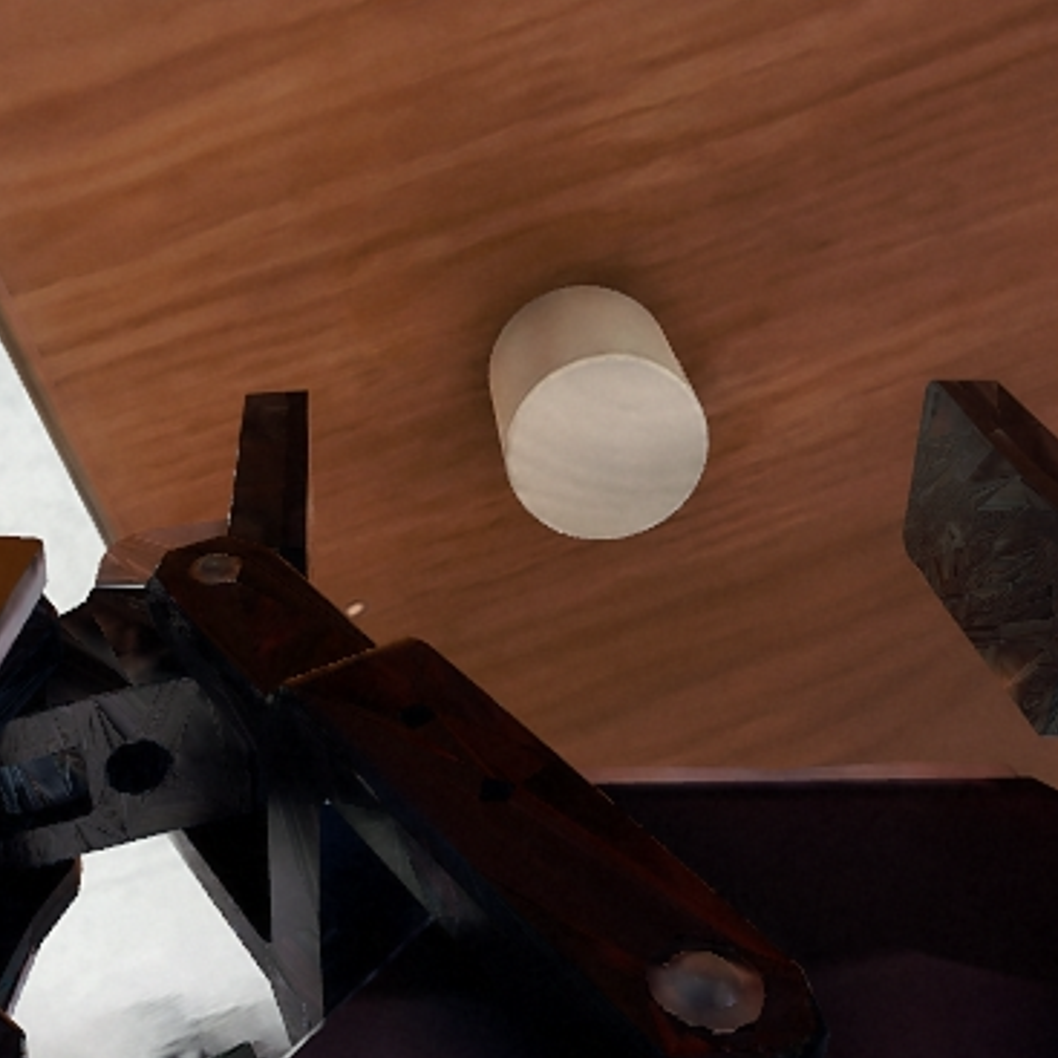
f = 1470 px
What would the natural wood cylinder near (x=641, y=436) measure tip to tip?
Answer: 4 centimetres.
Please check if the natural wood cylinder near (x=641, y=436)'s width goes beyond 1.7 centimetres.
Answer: Yes.
